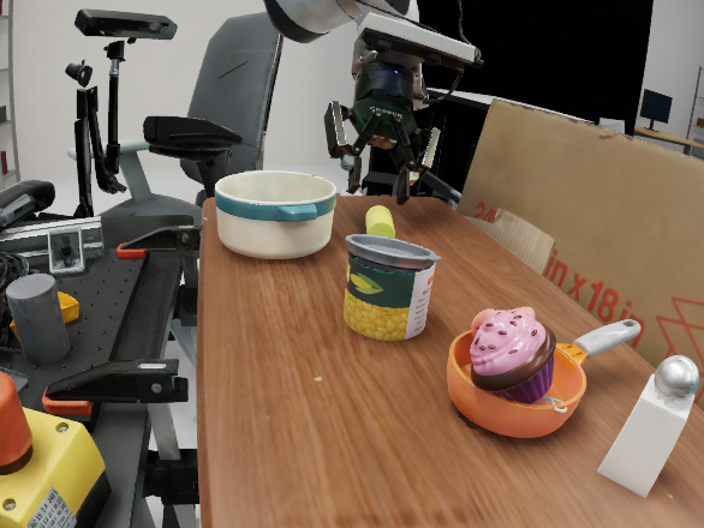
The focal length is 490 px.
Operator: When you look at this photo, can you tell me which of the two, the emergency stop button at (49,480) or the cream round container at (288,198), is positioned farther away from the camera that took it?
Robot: cream round container
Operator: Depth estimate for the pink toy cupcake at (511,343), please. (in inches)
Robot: 9.2
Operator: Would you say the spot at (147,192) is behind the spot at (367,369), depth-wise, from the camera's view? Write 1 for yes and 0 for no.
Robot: 1
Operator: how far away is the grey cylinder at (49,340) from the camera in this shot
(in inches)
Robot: 12.9
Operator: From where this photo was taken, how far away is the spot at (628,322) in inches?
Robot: 12.7
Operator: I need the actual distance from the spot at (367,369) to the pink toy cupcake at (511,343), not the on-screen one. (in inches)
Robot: 4.5
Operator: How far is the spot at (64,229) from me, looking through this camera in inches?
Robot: 18.8
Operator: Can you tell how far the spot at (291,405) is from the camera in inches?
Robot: 10.9
